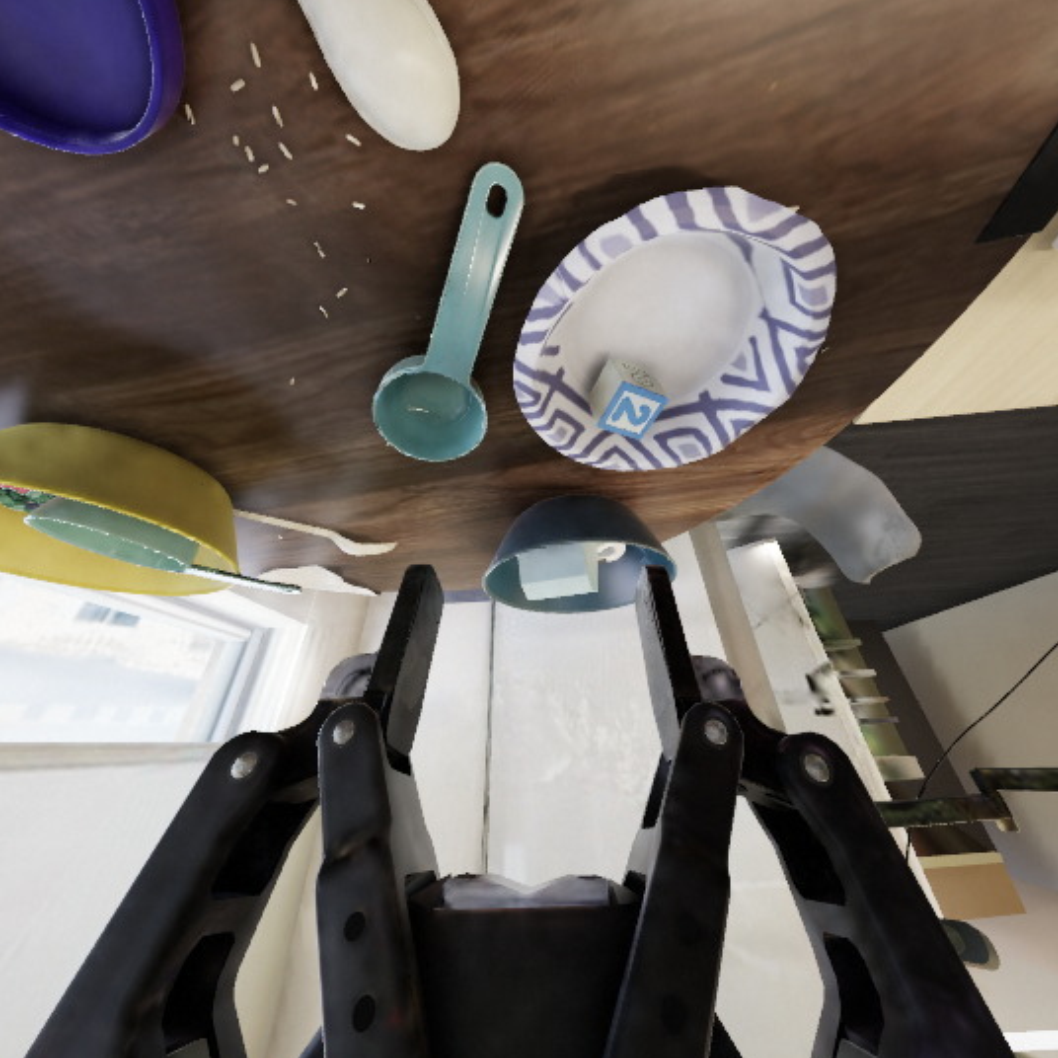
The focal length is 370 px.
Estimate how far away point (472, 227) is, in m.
0.149
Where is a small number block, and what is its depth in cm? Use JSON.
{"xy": [634, 411], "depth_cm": 20.3}
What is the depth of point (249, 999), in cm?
96.8
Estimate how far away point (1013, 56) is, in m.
0.124
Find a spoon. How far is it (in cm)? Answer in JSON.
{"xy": [419, 111], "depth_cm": 12.1}
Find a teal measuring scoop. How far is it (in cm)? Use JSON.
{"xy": [453, 411], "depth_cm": 23.5}
